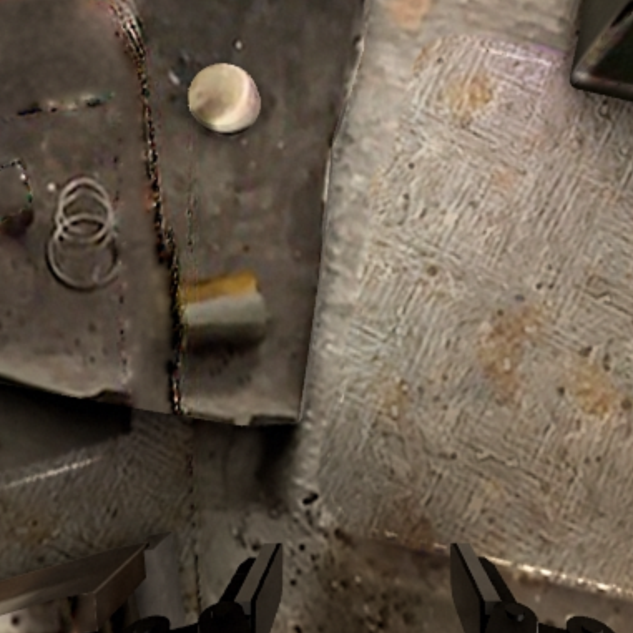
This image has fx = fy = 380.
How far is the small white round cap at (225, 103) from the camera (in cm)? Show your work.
Real size ≈ 4.1 cm
Edge pixels: (207, 66), (240, 132)
Apparent size = √((240 − 207)² + (132 − 66)²) = 74 px
Distance = focal length × real size ÷ apparent size = 380 × 4.1 ÷ 74 = 21.1 cm
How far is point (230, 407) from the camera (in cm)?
21.8
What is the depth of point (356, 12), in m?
0.24
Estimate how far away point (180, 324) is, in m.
0.22
